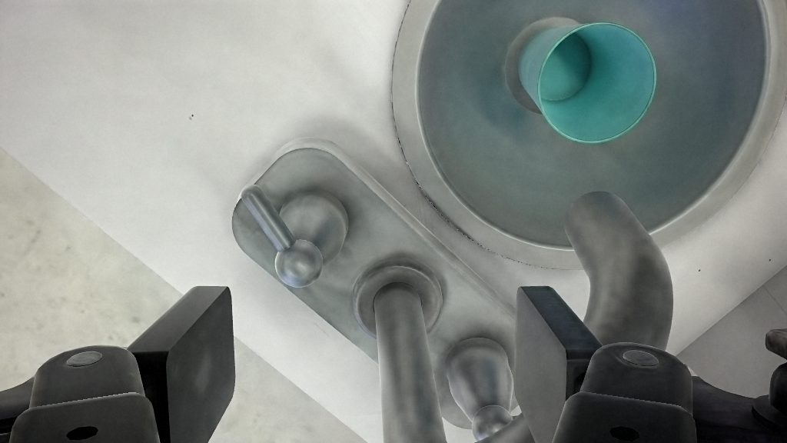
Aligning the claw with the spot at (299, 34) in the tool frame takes 34 mm left and 68 mm up.
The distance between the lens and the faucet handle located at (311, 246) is 246 mm.
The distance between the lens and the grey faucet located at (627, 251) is 175 mm.
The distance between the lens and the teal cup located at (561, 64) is 345 mm.
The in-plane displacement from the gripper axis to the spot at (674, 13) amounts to 133 mm right and 81 mm up.
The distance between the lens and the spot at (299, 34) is 281 mm.
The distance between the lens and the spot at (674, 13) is 321 mm.
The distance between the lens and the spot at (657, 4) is 324 mm.
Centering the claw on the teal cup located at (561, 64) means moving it 87 mm right and 59 mm up.
